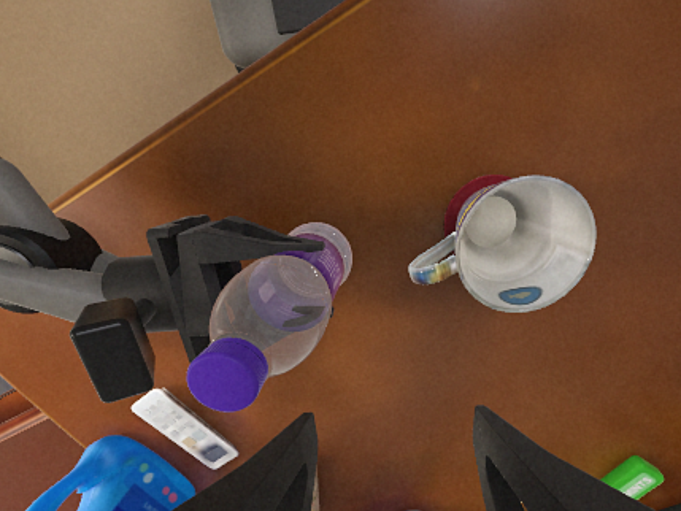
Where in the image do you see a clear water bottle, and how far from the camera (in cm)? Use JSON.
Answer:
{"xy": [291, 297], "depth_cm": 19.4}

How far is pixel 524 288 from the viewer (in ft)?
0.86

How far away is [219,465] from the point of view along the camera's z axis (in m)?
0.45

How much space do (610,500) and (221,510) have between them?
2.52 inches

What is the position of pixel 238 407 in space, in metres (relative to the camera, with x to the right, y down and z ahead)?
(-0.041, 0.070, 0.155)

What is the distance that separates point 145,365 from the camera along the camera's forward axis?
0.19 meters

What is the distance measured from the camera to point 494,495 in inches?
3.06

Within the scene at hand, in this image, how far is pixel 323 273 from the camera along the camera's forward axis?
0.25 metres

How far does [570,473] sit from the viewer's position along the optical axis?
54 mm

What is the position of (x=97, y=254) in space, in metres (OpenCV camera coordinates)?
(-0.172, 0.011, 0.308)

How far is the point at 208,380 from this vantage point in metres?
0.15

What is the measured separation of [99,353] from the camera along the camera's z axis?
18.4cm

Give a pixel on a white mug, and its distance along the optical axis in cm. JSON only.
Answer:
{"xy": [496, 246], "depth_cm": 32.9}
